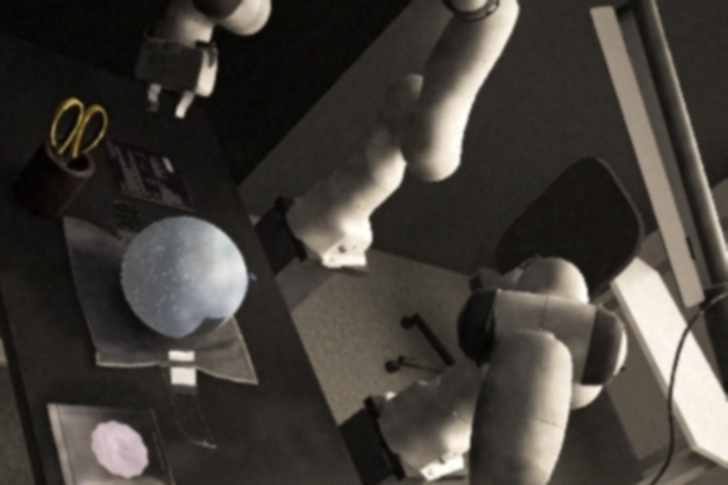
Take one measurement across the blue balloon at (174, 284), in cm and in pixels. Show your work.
Physical span ≈ 17.8 cm
Endpoints: (140, 319), (225, 235)
Span in pixels = √((225 - 140)² + (319 - 235)²) = 120 px
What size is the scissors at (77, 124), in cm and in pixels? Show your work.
Physical span ≈ 9.2 cm
Endpoints: (52, 150), (96, 106)
Span in pixels = √((96 - 52)² + (150 - 106)²) = 62 px
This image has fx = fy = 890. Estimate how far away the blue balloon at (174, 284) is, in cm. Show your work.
Depth = focal length × physical span / span in pixels = 890 × 17.8 / 120 = 132.0 cm
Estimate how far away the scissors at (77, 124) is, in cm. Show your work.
Depth = focal length × physical span / span in pixels = 890 × 9.2 / 62 = 132.1 cm
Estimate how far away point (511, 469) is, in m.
1.04
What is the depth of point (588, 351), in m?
1.12
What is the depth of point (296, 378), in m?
1.57
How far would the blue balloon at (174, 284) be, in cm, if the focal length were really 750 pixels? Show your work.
Depth = focal length × physical span / span in pixels = 750 × 17.8 / 120 = 111.2 cm
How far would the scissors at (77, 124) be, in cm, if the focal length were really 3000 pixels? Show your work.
Depth = focal length × physical span / span in pixels = 3000 × 9.2 / 62 = 445.2 cm
